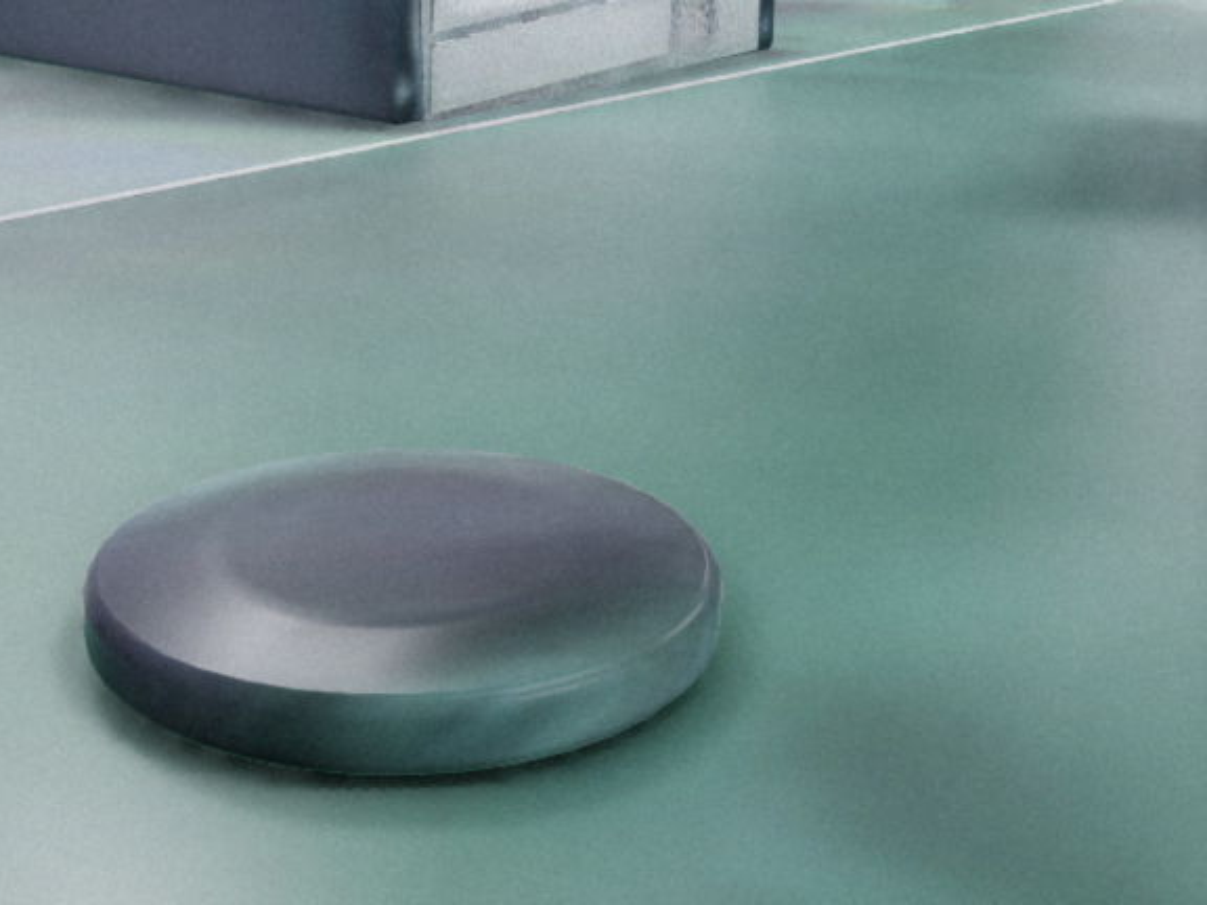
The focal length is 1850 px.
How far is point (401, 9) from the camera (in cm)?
48.7
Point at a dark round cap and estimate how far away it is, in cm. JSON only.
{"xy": [271, 575], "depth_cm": 19.7}
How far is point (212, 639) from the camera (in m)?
0.185
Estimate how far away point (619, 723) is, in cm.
18.2
